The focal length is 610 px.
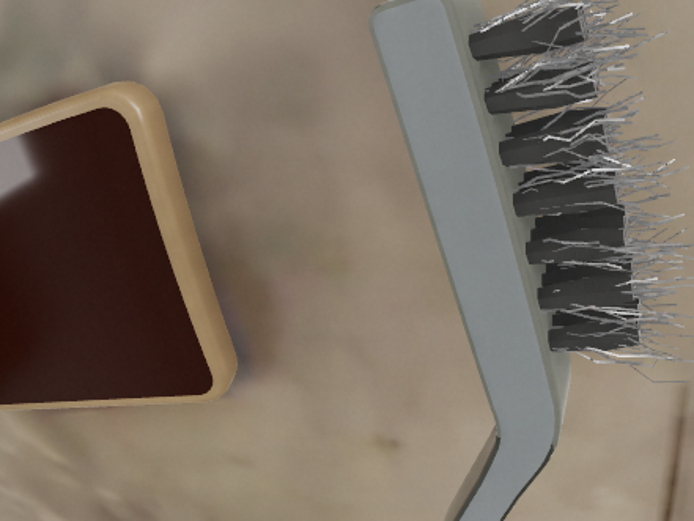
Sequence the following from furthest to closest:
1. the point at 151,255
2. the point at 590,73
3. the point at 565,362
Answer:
the point at 151,255, the point at 565,362, the point at 590,73

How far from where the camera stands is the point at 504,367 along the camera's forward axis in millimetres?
65

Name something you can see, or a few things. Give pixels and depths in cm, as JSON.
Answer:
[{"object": "grey wire brush", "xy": [460, 115], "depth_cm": 5.4}]

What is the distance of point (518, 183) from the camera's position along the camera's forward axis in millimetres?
61

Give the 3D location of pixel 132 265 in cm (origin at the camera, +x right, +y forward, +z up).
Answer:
(-4.7, 12.9, 0.0)

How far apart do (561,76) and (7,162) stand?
0.12 metres

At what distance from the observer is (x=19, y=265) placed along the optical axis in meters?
0.14

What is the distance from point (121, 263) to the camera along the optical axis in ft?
0.43

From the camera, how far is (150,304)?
0.13m

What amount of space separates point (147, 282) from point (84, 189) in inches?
0.97

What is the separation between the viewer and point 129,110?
0.11 metres

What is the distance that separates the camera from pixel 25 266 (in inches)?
5.34

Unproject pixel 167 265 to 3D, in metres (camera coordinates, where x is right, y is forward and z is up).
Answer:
(-0.038, 0.128, 0.000)

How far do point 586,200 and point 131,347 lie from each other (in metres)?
0.12

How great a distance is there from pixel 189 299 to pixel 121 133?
0.04 meters

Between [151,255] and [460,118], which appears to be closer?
[460,118]

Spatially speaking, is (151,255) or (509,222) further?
(151,255)

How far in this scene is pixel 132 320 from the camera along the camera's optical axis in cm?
13.6
